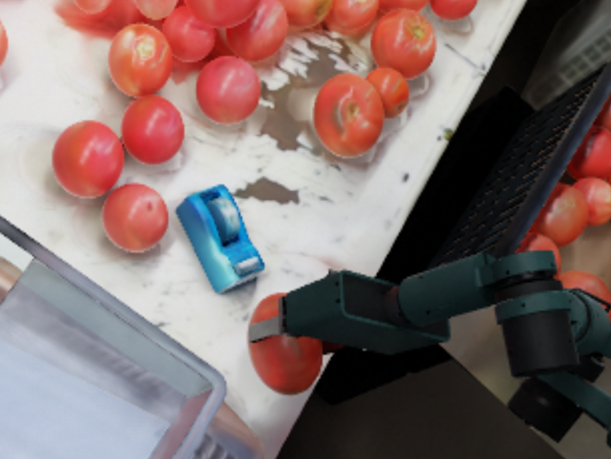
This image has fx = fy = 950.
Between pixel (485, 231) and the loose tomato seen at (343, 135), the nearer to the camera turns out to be the loose tomato seen at (343, 135).
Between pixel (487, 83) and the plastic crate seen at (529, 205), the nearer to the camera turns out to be the plastic crate seen at (529, 205).
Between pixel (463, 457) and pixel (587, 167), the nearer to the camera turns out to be pixel (587, 167).
